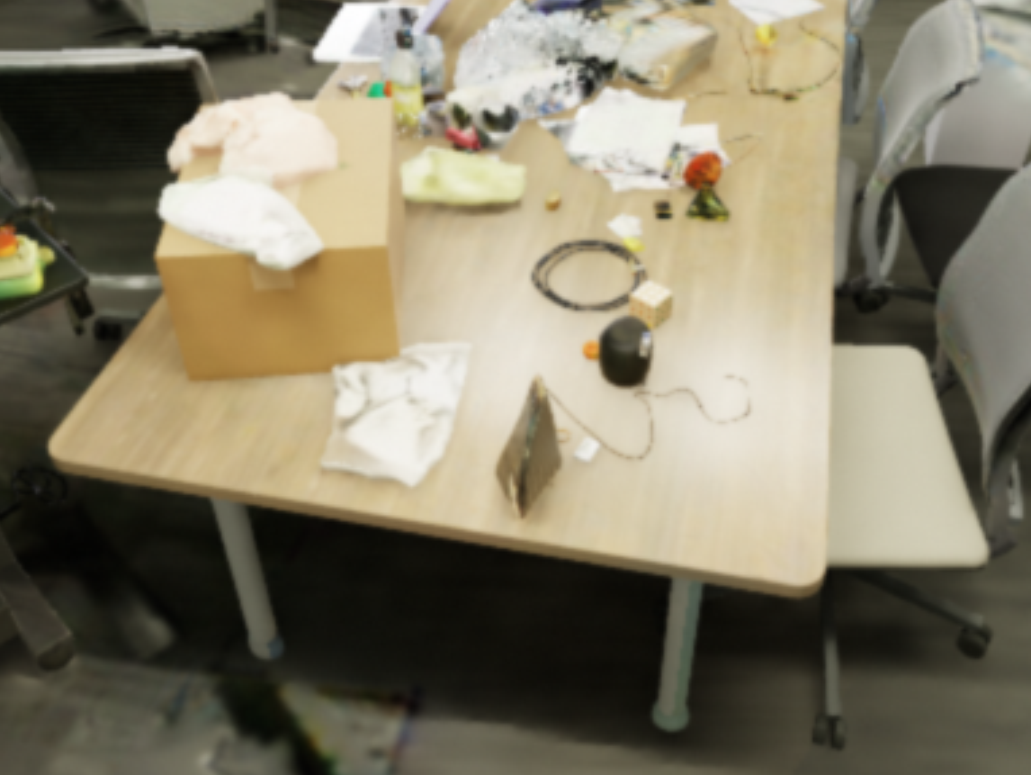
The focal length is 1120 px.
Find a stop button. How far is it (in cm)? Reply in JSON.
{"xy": [14, 276], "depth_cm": 170.3}
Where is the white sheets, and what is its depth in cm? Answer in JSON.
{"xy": [649, 133], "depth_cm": 249.3}
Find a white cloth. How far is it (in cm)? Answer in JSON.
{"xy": [403, 392], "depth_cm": 183.2}
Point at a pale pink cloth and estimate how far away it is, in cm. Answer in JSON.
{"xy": [260, 141], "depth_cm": 186.2}
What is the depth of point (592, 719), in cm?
220.0
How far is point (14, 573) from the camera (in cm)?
225.7
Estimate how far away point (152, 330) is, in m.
1.970
